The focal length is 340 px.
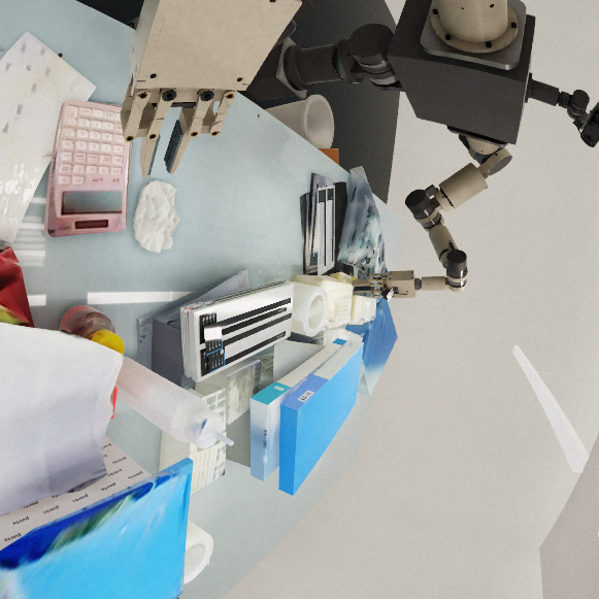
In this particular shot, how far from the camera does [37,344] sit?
0.271 meters

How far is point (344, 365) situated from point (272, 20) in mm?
677

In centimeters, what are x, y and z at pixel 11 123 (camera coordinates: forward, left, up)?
(25.2, 33.2, 20.3)

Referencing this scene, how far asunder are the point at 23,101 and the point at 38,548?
18.77 inches

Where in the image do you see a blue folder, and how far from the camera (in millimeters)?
(128, 539), 287 millimeters

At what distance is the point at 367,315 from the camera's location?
3.523 feet

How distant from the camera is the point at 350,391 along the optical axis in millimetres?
810

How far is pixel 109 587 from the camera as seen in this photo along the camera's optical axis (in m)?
0.258

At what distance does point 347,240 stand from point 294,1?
0.913 m

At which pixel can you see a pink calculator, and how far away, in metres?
[92, 166], 0.356 metres

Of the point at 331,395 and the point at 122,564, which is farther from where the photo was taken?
the point at 331,395

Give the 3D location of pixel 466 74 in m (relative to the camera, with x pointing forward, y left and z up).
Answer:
(0.464, -0.297, 0.406)

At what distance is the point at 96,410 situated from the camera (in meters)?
0.356

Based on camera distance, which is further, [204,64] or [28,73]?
[28,73]

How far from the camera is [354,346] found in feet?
2.651

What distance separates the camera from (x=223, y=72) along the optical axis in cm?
18.4

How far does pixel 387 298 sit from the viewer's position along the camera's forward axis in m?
0.981

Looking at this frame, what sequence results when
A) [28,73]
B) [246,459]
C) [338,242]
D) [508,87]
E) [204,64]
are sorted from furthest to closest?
[338,242]
[246,459]
[508,87]
[28,73]
[204,64]

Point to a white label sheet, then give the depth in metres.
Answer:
(17,136), 0.264 metres

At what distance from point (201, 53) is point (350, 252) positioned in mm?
909
